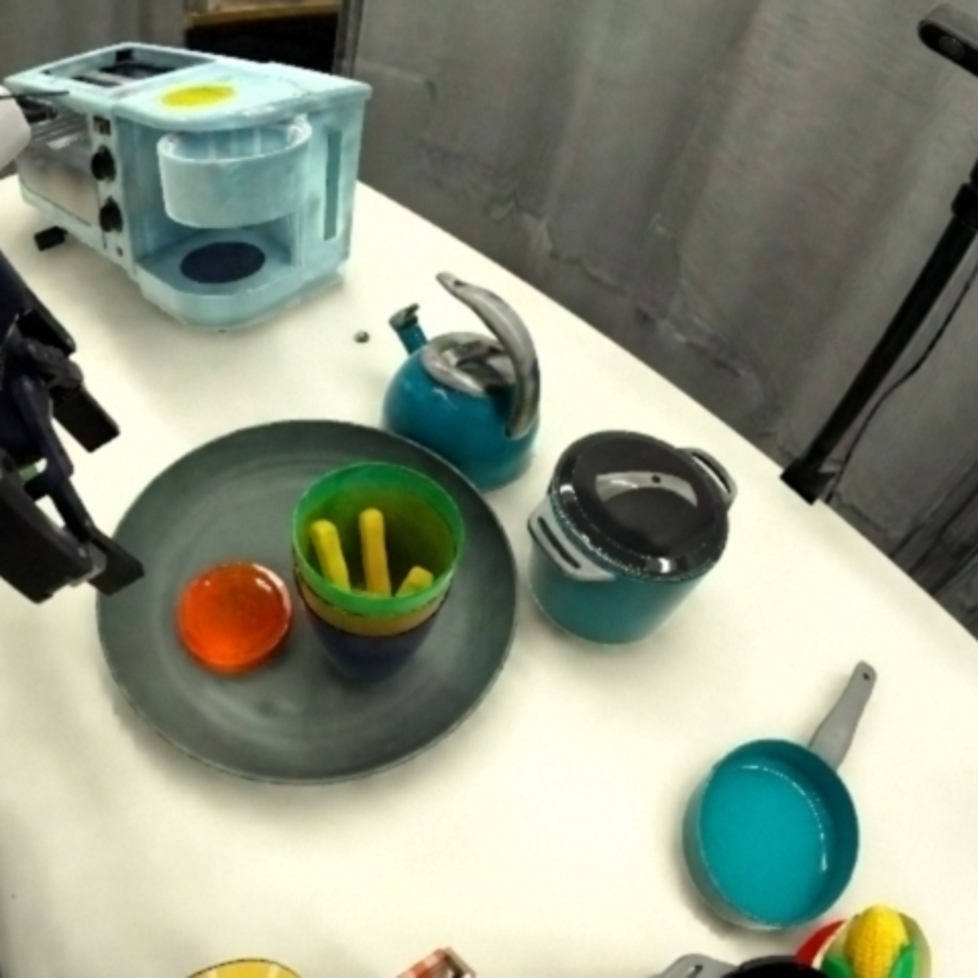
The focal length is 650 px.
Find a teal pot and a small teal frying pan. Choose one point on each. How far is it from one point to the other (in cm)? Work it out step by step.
Teal pot: pixel (618, 614), depth ≈ 36.1 cm
Small teal frying pan: pixel (744, 866), depth ≈ 30.7 cm
Difference across the image ≈ 16.4 cm
Depth difference = 36.1 − 30.7 = 5.4 cm
Total distance = √(difference across the image² + depth difference²) = √(16.4² + 5.4²) = 17.3 cm
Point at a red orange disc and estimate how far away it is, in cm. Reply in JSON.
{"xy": [233, 598], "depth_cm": 36.1}
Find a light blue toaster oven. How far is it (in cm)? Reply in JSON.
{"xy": [233, 257], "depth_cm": 55.4}
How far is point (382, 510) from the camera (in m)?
0.329
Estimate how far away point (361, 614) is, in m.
0.268
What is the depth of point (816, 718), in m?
0.381
